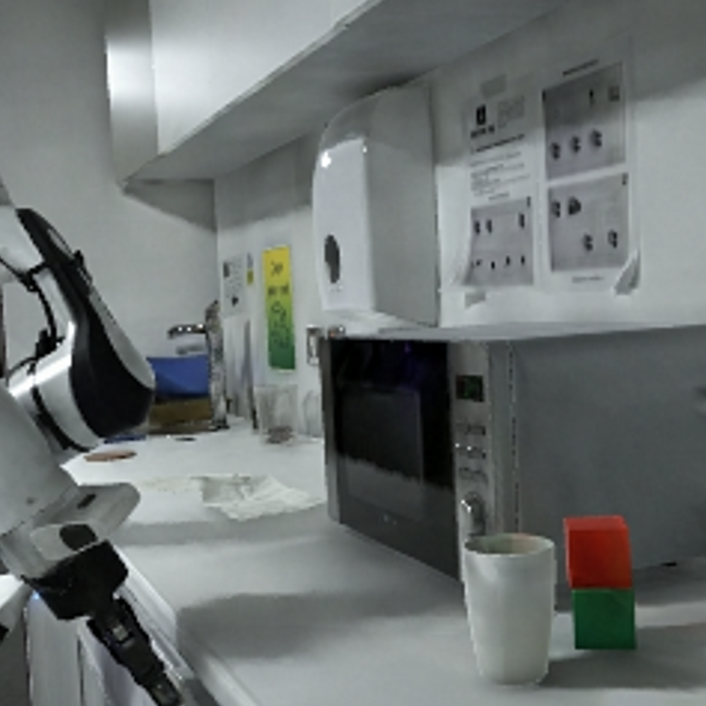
Physically, the white cup at <504, 570> is about 118 millimetres in length.
Side to side, the width of the white cup at <504, 570> is about 64 millimetres.
To fit around the red block at <594, 567>, the fingers should spread 52 millimetres.
When the base cabinet door at <75, 704> and the white cup at <504, 570> are compared by camera distance, the farther is the base cabinet door.
